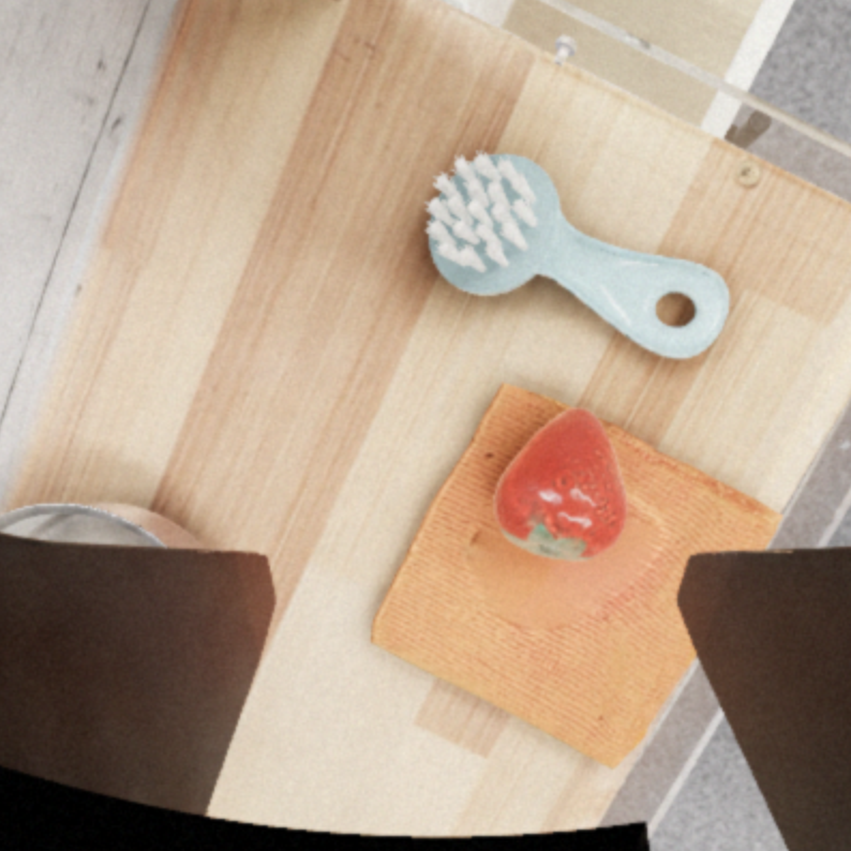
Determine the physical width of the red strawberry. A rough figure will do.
Roughly 0.04 metres
